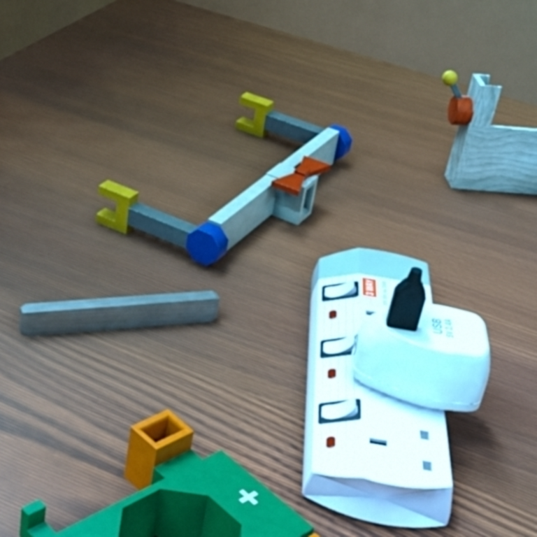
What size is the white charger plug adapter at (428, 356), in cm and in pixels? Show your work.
Physical size ≈ 6.6 cm
Endpoints: (375, 312), (481, 400)
Size in the image = √((481 − 375)² + (400 − 312)²) = 138 px
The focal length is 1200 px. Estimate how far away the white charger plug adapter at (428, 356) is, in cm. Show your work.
Depth = focal length × physical size ÷ size in the image = 1200 × 6.6 ÷ 138 = 57.4 cm
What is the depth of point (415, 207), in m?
0.824
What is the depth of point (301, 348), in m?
0.667
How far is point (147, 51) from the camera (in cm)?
99.6
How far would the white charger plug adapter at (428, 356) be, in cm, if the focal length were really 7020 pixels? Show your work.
Depth = focal length × physical size ÷ size in the image = 7020 × 6.6 ÷ 138 = 335.7 cm
